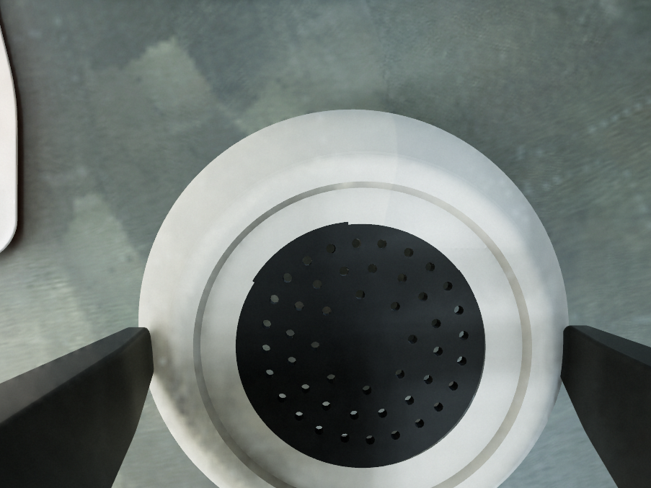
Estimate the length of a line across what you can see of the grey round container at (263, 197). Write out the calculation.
True span ≈ 8.5 cm
Edges: (139, 298), (562, 347)
Span in the image = √((562 - 139)² + (347 - 298)²) = 426 px
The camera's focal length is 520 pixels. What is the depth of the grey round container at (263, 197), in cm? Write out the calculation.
Distance from the camera = focal length × true span / span in the image = 520 × 8.5 / 426 = 10.4 cm
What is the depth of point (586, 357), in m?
0.096
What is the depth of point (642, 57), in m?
0.240
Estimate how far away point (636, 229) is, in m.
0.237
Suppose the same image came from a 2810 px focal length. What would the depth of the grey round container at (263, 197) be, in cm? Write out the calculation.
Distance from the camera = focal length × true span / span in the image = 2810 × 8.5 / 426 = 56.1 cm
